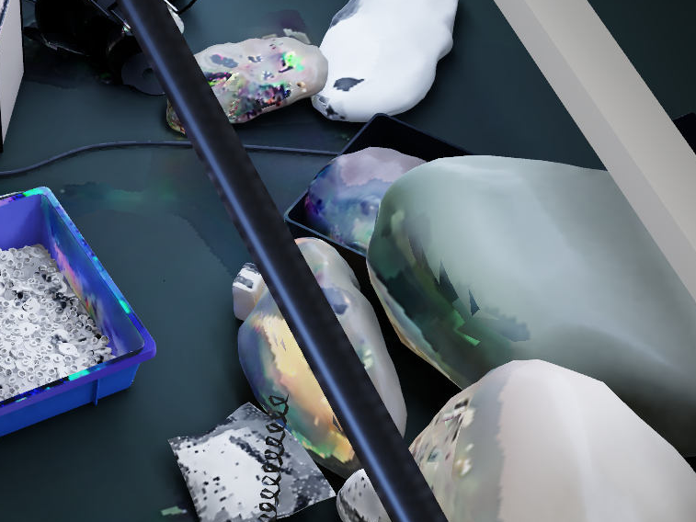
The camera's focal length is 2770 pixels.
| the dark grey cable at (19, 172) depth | 2.87 m |
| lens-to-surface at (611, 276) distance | 2.51 m |
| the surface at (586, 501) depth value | 2.25 m |
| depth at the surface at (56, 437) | 2.62 m |
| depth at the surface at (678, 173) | 2.27 m |
